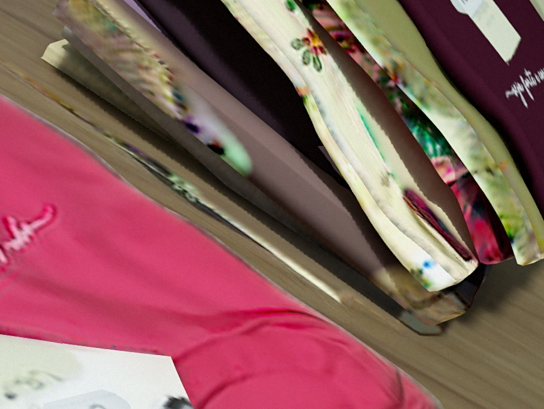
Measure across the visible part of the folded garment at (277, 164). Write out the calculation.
Actual size ≈ 22.6 cm
Endpoints: (56, 5), (472, 304)
Size in pixels = √((472 − 56)² + (304 − 5)²) = 512 px
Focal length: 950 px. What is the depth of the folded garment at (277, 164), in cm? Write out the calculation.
Distance = focal length × actual size ÷ size in pixels = 950 × 22.6 ÷ 512 = 41.9 cm
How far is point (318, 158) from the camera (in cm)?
42.6
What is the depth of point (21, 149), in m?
0.352
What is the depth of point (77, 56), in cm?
47.3
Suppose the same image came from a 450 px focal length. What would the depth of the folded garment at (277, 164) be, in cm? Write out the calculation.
Distance = focal length × actual size ÷ size in pixels = 450 × 22.6 ÷ 512 = 19.9 cm
